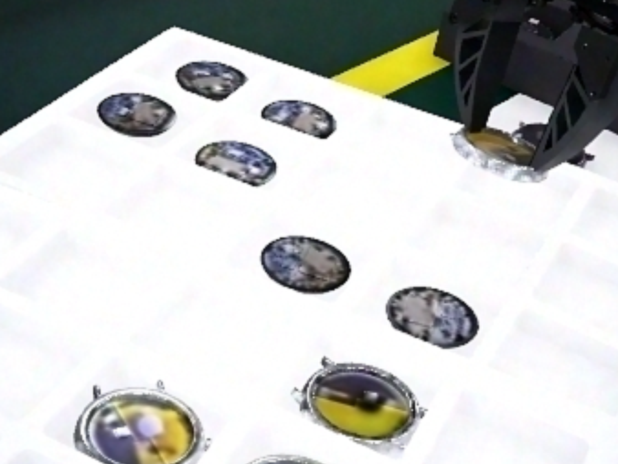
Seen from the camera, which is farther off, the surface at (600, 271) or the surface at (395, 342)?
The surface at (600, 271).
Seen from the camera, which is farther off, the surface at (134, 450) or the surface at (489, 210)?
The surface at (489, 210).
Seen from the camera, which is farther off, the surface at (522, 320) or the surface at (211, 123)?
The surface at (211, 123).
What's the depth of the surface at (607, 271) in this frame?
Approx. 0.732 metres.
